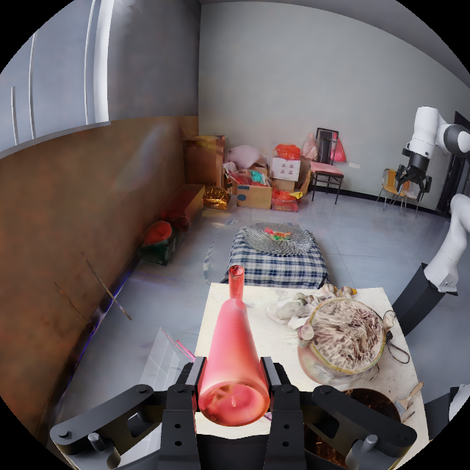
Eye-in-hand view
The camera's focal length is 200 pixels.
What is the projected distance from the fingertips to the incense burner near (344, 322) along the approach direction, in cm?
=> Around 18.6 cm
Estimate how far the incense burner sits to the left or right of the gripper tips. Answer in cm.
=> 19.8 cm to the right
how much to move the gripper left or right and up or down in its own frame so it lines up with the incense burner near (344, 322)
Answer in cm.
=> 19.8 cm to the right; 4.5 cm down
